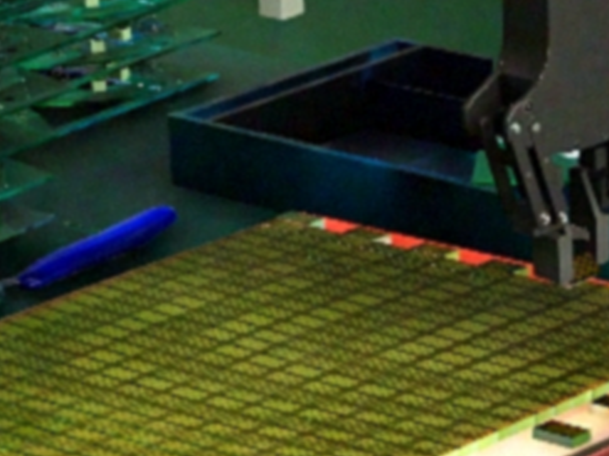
As the crow flies, the blue handled pliers at (x=87, y=250) to the point at (x=489, y=292) is 0.21 m.
Of the point at (x=373, y=107) and the point at (x=489, y=292), the shallower in depth is the point at (x=489, y=292).
Of the two, the point at (x=334, y=181) and the point at (x=511, y=351), the farther is the point at (x=334, y=181).
Of the point at (x=316, y=400) and the blue handled pliers at (x=87, y=250), nearest the camera position is the point at (x=316, y=400).
Going straight from the point at (x=316, y=400) to the point at (x=373, y=107) covers 0.42 m.
A string stretched from the point at (x=395, y=235) to the point at (x=35, y=267) would measure 0.16 m.
